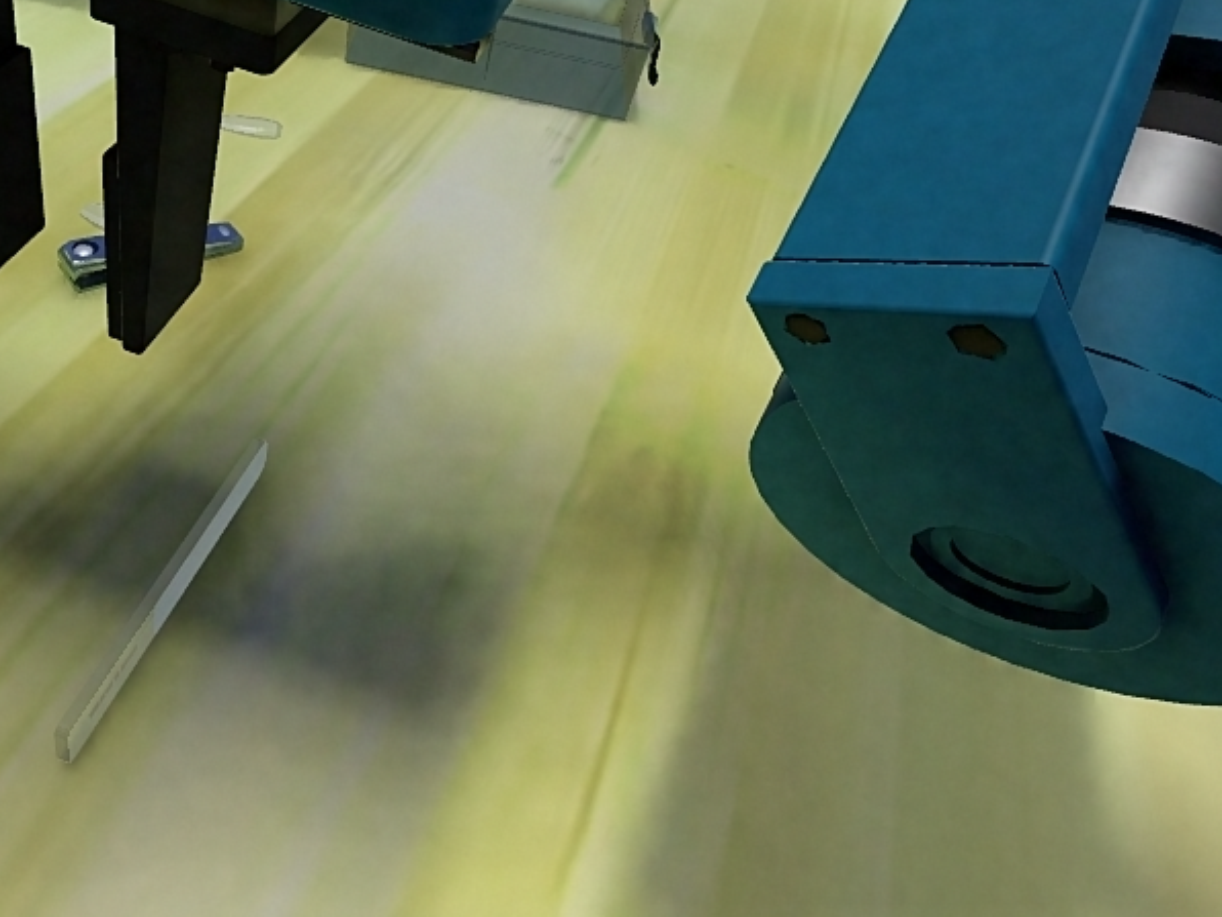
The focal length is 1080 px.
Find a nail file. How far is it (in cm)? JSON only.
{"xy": [107, 678], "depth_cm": 21.9}
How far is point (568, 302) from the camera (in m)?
0.36
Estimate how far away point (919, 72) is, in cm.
13.4
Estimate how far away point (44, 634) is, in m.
0.24
